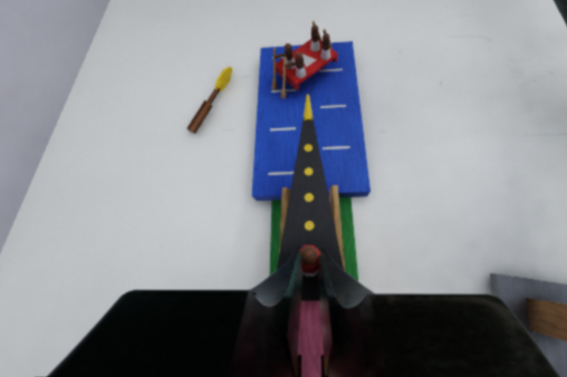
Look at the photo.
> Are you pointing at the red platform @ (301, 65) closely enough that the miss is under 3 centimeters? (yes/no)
No
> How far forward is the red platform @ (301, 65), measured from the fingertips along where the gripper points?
About 18.0 centimeters
